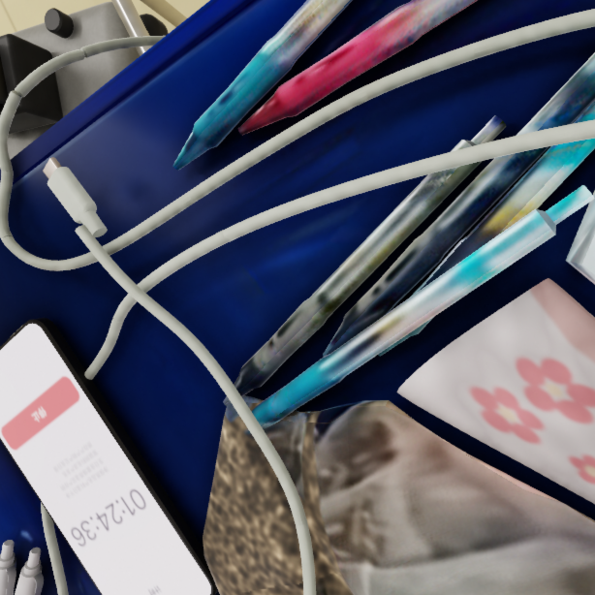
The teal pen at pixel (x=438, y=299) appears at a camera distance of 13.6 centimeters.
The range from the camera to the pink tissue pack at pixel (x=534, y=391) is 13.2 centimeters.
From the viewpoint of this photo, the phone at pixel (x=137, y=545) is 21.5 centimeters away.
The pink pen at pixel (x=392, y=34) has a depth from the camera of 14.4 centimeters.
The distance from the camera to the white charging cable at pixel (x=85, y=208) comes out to 17.7 centimeters.
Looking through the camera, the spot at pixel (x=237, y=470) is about 18.5 centimeters away.
